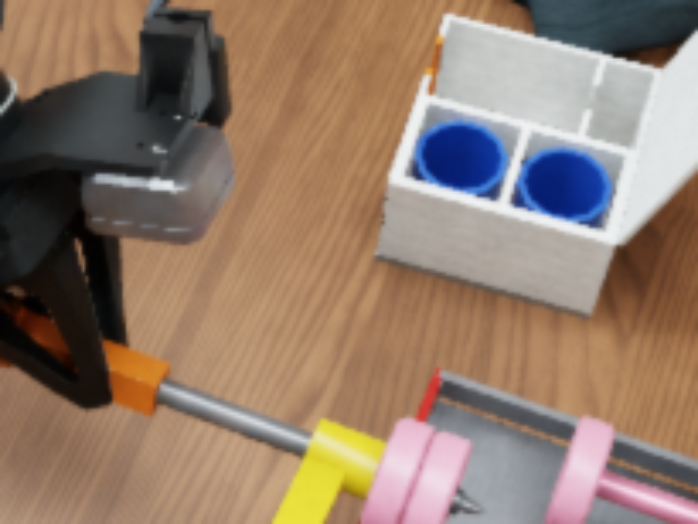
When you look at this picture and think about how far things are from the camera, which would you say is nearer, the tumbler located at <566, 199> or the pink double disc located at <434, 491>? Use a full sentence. In the depth comparison of the tumbler located at <566, 199> and the pink double disc located at <434, 491>, the closer one is the pink double disc.
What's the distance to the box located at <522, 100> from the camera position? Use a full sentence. The box located at <522, 100> sits 988 mm from the camera.
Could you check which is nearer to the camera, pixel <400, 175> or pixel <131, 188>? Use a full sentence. From the camera's viewpoint, the closer of pixel <400, 175> and pixel <131, 188> is pixel <131, 188>.
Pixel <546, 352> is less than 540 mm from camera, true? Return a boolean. False
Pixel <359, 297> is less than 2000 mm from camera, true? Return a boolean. True
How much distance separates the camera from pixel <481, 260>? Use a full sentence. The distance between the lens and pixel <481, 260> is 926 mm.
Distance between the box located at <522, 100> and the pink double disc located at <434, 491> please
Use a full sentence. The vector from the box located at <522, 100> to the pink double disc located at <434, 491> has a length of 347 mm.
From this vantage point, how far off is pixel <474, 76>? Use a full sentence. Pixel <474, 76> sits 983 mm from the camera.
